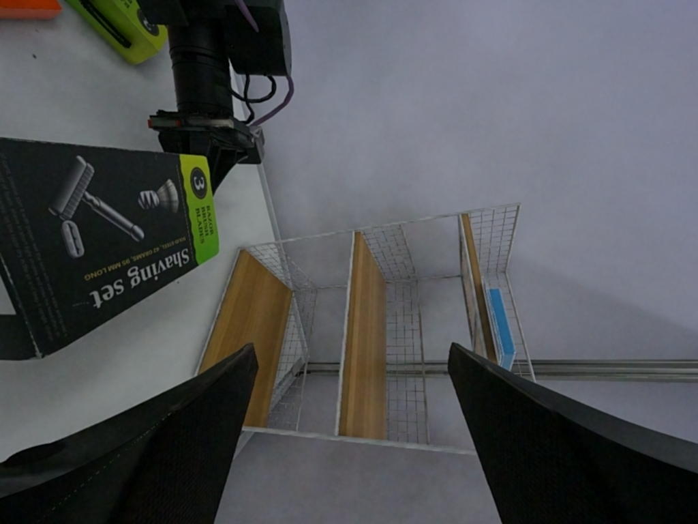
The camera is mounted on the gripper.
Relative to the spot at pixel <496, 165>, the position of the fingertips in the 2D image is lower.
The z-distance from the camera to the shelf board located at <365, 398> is 38.0 centimeters.
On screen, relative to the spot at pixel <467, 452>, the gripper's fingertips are higher.
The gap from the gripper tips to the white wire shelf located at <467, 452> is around 22.9 centimeters.
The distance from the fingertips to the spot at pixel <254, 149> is 36.5 centimeters.
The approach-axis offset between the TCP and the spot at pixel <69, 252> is 4.4 centimeters.
